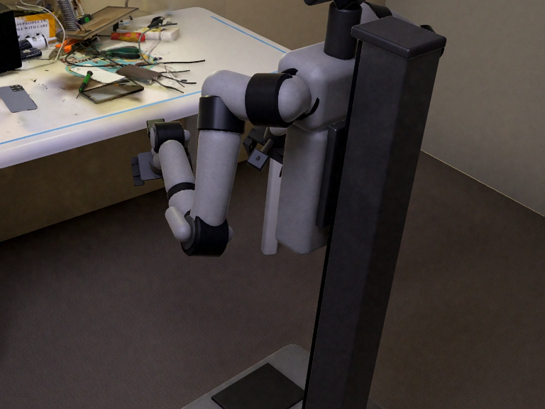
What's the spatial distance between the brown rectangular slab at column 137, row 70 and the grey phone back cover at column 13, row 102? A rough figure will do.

38 cm

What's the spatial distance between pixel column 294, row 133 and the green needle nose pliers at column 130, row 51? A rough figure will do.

111 cm

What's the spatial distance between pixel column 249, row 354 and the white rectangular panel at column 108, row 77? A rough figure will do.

91 cm

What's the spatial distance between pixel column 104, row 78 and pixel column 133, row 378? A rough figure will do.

85 cm

